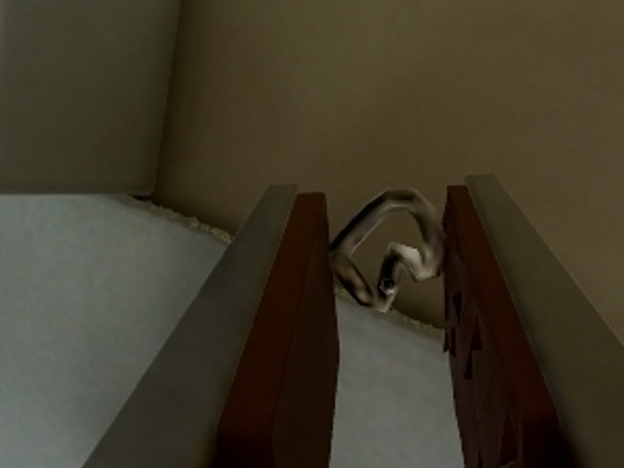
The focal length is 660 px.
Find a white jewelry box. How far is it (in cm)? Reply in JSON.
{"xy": [62, 121], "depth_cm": 18.3}
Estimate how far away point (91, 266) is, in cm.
22.6
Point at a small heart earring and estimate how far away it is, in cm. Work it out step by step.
Location: (431, 249)
Opposite edges: (339, 281), (438, 215)
Size in the image = sqrt((438 - 339)^2 + (281 - 215)^2) = 119 px
Real size: about 1.3 cm
Distance = focal length * real size / size in the image = 660 * 1.3 / 119 = 7.2 cm
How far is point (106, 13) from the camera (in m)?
0.183
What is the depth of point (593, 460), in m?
0.031
